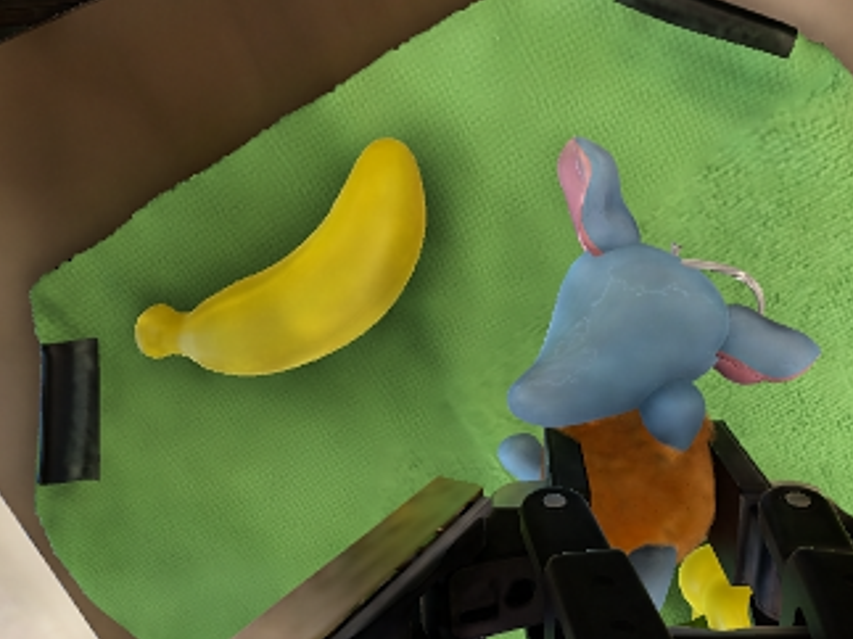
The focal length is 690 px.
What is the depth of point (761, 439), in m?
0.23
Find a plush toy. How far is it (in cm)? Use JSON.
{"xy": [611, 381], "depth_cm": 13.6}
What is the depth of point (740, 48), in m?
0.19
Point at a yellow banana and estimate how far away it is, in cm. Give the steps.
Location: (352, 283)
Endpoints: (198, 363), (424, 195)
Size in pixels = √((424 - 198)² + (363 - 195)²) = 282 px
Real size ≈ 7.9 cm
Depth = focal length · real size / size in pixels = 690 · 7.9 / 282 = 19.3 cm
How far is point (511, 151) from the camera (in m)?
0.20
